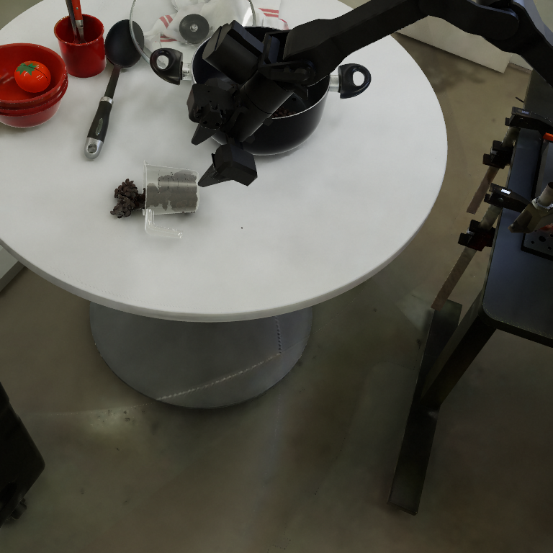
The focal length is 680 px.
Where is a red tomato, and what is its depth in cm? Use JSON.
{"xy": [32, 73], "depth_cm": 116.9}
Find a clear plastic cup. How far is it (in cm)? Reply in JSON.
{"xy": [169, 184], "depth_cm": 106.1}
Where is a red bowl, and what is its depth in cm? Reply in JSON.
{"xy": [42, 104], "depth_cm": 113.4}
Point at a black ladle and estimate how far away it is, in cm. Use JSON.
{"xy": [126, 58], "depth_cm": 131.9}
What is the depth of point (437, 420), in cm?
168.0
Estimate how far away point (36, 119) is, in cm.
116.4
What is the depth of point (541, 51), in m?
0.839
